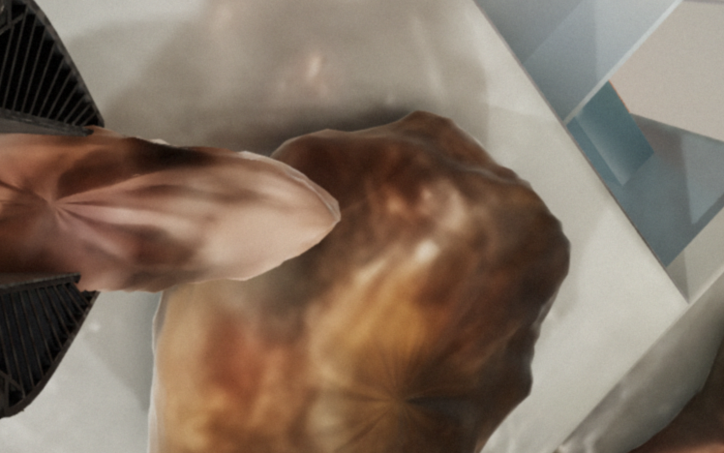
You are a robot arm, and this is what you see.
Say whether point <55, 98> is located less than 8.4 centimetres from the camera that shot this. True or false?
False.
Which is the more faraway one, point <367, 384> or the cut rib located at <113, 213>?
point <367, 384>
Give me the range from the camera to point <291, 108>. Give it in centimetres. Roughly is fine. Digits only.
29
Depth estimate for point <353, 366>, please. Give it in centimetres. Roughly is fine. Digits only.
26
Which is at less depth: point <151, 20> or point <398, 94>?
point <151, 20>
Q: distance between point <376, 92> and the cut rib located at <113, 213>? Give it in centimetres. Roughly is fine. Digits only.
13
